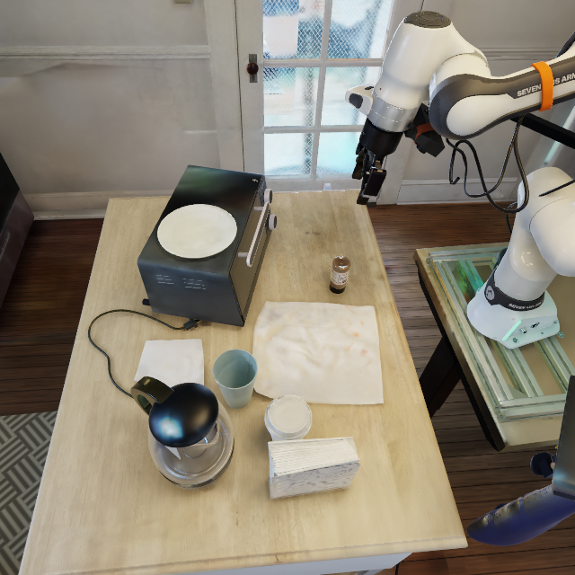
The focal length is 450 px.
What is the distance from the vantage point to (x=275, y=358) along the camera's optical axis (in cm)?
106.6

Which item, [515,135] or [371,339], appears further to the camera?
[371,339]

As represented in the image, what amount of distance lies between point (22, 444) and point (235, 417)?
4.233ft

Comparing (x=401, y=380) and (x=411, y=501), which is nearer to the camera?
(x=411, y=501)

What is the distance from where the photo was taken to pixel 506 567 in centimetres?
159.3

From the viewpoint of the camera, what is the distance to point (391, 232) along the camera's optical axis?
103.92 inches

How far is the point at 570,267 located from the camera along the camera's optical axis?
2.694 ft

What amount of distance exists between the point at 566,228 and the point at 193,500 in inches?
33.67

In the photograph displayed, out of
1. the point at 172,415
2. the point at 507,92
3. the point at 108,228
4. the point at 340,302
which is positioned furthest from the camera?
the point at 108,228

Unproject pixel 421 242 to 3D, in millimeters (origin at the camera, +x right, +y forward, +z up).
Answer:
(768, 2597, 259)

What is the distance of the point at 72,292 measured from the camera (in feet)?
7.506

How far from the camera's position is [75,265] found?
94.50 inches

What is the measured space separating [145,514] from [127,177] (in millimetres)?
2059

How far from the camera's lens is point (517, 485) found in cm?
176.8

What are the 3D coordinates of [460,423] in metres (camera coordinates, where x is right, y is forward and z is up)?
(0.731, 1.920, -0.575)

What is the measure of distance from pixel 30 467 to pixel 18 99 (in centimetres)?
164.0

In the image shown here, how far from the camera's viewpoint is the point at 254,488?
0.884 metres
